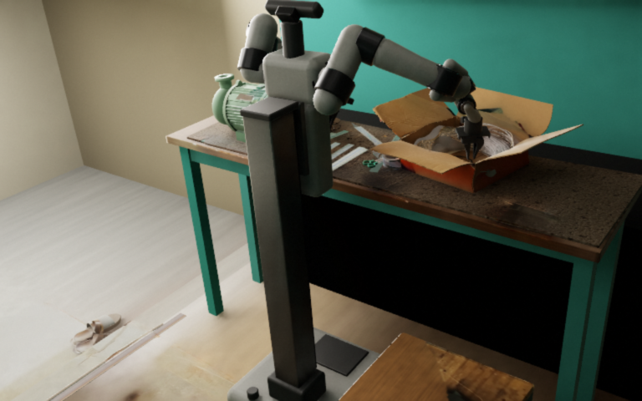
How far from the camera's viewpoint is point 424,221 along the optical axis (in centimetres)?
200.9

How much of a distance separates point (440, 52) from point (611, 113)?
76.9 cm

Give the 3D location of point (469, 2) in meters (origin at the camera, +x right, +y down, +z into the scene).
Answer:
(0.627, -0.836, 2.682)

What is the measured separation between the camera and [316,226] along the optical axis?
2.94m

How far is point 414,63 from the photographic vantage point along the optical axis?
5.475ft

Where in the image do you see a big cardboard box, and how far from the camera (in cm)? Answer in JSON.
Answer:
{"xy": [401, 117], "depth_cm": 214.9}

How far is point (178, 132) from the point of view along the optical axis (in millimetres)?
2589

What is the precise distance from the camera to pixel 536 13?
253.6cm

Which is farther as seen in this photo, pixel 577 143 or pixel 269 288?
pixel 577 143

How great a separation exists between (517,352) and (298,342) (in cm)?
101.8

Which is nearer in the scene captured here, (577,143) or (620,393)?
(620,393)

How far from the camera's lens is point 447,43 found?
9.238 feet

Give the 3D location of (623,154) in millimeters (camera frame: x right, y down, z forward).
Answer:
(1218, -184, 2556)

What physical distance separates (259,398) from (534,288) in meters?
1.09

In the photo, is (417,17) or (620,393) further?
(417,17)

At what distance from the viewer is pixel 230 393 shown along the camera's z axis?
2.22m

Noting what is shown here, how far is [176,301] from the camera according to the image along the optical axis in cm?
307.2

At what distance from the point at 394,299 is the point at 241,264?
90.8 centimetres
